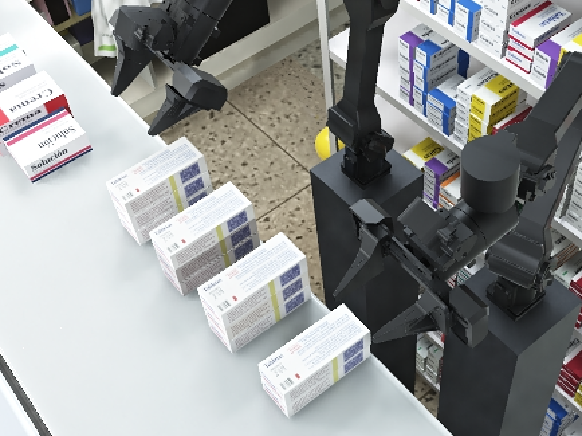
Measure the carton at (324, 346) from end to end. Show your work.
True size ≈ 11.1 cm
Endpoints: (270, 387), (359, 320)
Size in pixels = √((359 - 270)² + (387 - 320)²) = 111 px
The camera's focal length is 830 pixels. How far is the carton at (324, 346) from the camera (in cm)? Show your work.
Depth = focal length · true size / size in pixels = 830 · 11.1 / 111 = 83.0 cm
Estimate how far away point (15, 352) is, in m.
0.91
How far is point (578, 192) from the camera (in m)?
1.67
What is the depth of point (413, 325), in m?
0.83
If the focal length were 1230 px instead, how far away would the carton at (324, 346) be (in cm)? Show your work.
Depth = focal length · true size / size in pixels = 1230 · 11.1 / 111 = 123.0 cm
